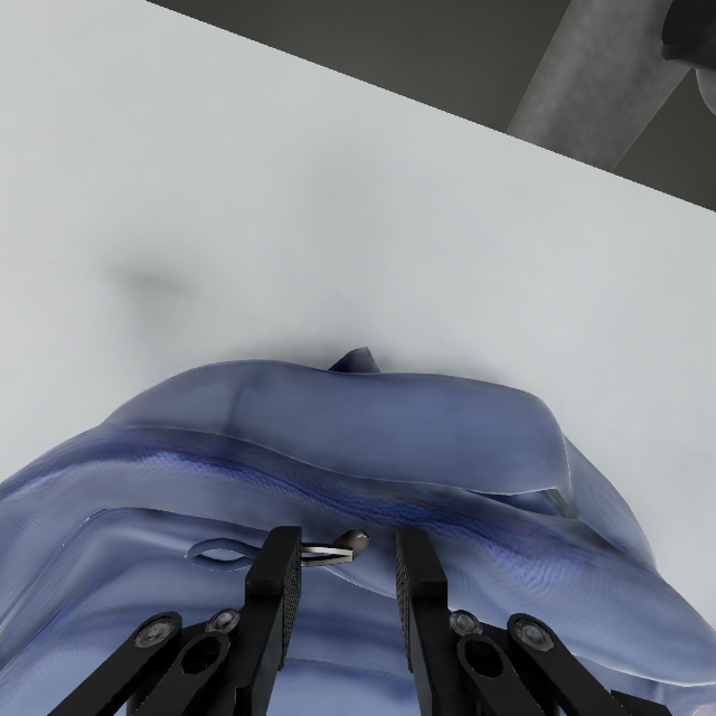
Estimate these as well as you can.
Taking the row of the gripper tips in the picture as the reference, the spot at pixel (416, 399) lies above it.
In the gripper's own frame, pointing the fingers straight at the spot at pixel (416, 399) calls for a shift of 2.3 centimeters right and 3.9 centimeters up.
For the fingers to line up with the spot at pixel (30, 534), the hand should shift 10.9 centimeters left.
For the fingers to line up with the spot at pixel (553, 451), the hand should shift 7.6 centimeters right.
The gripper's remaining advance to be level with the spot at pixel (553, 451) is 3.2 centimeters.
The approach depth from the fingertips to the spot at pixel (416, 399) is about 2.6 centimeters.
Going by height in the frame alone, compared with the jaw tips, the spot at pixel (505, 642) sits lower.
